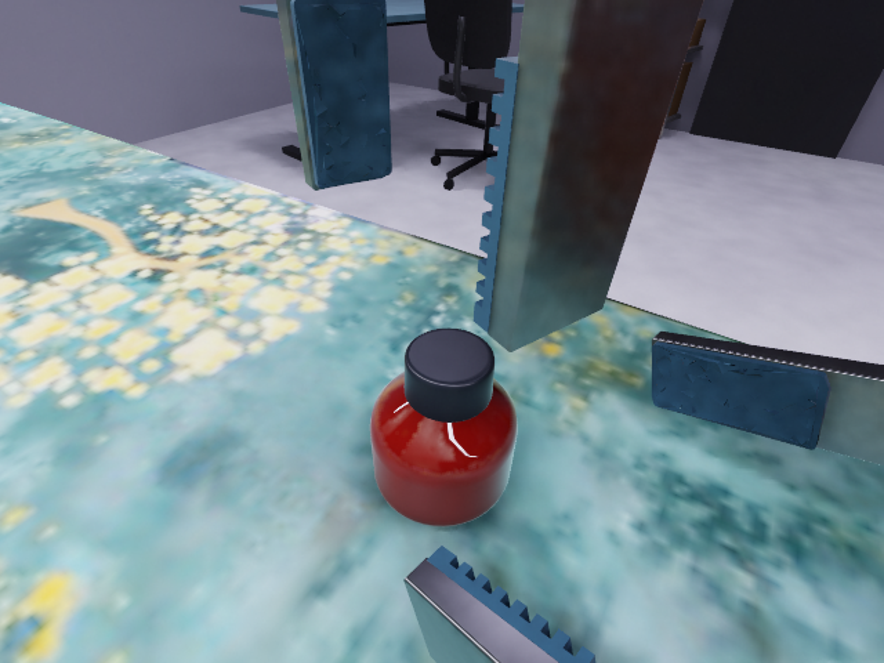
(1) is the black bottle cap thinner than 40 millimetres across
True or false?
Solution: True
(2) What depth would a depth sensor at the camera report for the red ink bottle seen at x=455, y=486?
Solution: 132 millimetres
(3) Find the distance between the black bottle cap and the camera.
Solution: 131 millimetres
